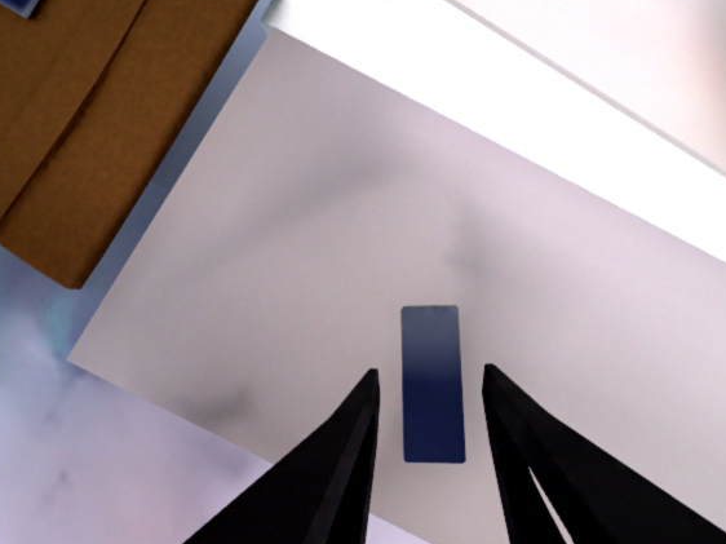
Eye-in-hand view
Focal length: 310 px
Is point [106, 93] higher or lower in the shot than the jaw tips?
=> higher
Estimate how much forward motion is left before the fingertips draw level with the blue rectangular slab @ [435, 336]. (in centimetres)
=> approx. 1.2 centimetres
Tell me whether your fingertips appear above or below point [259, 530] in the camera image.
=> above
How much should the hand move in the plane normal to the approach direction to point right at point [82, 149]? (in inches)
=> left 6.5 inches; up 2.8 inches
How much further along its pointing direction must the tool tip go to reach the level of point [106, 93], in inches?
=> approx. 3.2 inches
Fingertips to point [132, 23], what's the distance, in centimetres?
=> approx. 21.2 centimetres
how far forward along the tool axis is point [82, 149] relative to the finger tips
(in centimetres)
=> approx. 6.9 centimetres
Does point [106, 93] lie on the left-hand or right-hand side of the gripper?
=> left
